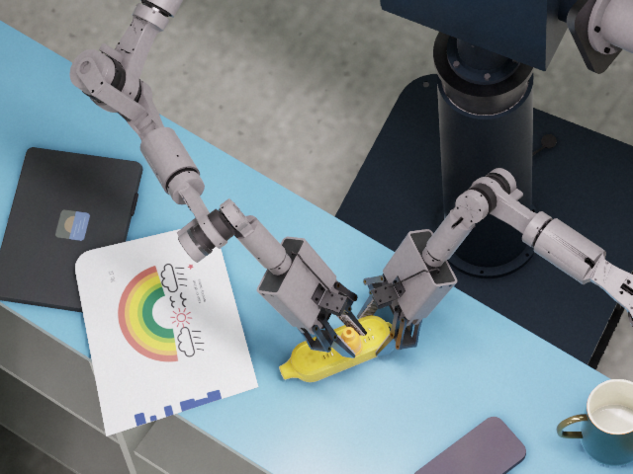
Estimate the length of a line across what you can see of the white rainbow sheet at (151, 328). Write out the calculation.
Real span ≈ 23.3 cm
Edges: (89, 345), (236, 306)
Apparent span = √((236 − 89)² + (345 − 306)²) = 152 px
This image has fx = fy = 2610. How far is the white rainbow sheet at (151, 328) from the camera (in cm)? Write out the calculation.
Distance = focal length × real span ÷ apparent span = 2610 × 23.3 ÷ 152 = 400.1 cm
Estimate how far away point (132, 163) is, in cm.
411.3
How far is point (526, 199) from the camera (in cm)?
448.3
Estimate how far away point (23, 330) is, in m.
4.472
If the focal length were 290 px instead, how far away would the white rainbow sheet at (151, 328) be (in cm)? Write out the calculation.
Distance = focal length × real span ÷ apparent span = 290 × 23.3 ÷ 152 = 44.5 cm
